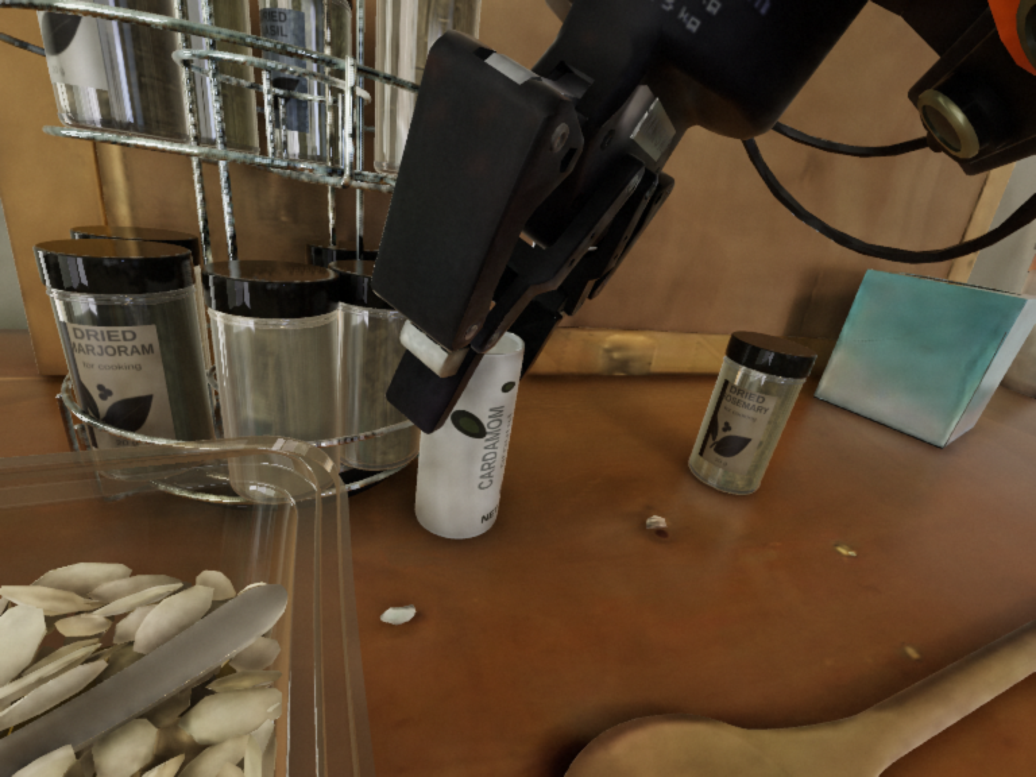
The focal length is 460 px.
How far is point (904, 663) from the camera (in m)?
0.18
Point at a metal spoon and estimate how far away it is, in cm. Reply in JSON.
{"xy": [120, 708], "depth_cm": 9.6}
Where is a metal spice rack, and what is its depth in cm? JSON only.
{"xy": [348, 118], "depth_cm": 13.5}
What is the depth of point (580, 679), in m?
0.16
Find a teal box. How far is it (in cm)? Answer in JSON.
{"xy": [916, 370], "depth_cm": 40.0}
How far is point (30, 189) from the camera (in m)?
0.25
